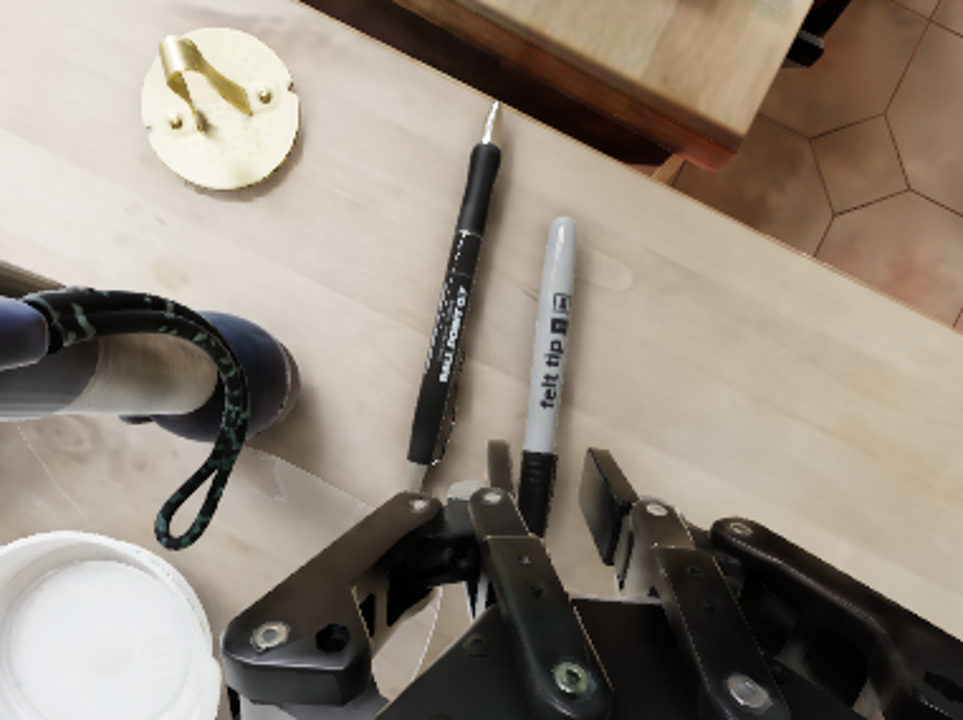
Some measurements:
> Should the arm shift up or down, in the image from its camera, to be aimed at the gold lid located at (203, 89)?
Up
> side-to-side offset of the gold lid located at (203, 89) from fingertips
Left 12.5 cm
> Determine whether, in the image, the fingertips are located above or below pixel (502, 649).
Above
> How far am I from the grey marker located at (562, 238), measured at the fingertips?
8.3 cm
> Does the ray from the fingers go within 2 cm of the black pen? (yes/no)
No
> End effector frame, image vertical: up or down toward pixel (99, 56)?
Up
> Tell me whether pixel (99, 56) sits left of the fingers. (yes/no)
Yes
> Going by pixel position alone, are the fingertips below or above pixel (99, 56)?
Below
